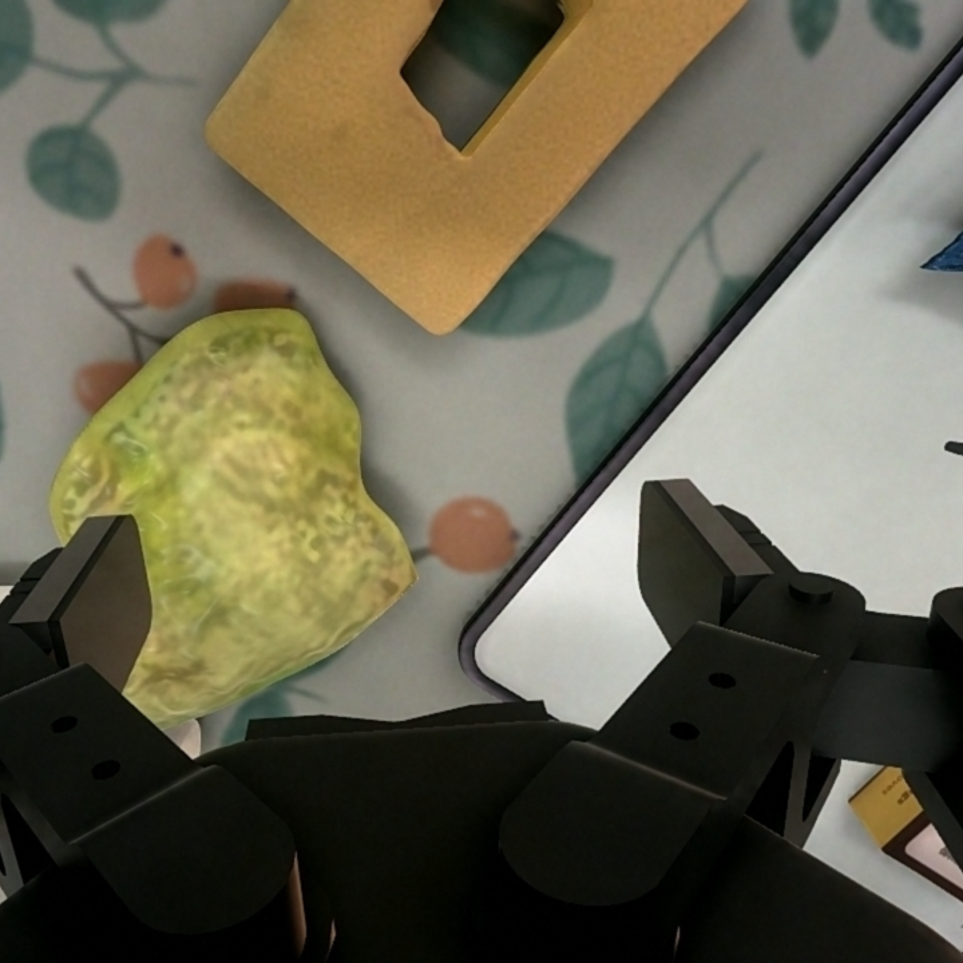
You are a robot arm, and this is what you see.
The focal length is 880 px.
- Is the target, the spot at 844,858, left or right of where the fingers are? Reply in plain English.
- right
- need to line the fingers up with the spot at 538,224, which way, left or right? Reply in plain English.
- Should be right.
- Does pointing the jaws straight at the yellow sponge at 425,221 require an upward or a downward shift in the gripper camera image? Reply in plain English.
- Shift up.
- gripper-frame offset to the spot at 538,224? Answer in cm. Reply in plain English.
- Move the gripper 3.2 cm to the right, 4.8 cm up and 5.0 cm forward.
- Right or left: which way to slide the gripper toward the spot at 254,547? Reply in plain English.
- Left, that's it.
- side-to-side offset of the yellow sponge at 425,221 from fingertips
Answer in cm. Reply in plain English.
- It's 0.8 cm to the right.
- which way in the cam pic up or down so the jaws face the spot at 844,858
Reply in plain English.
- Shift down.
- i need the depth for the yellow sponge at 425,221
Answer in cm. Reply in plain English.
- The yellow sponge at 425,221 sits about 18.6 cm away.
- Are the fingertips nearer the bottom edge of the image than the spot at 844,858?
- No.
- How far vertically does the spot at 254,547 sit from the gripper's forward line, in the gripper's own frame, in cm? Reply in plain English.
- Jog 2.6 cm down.
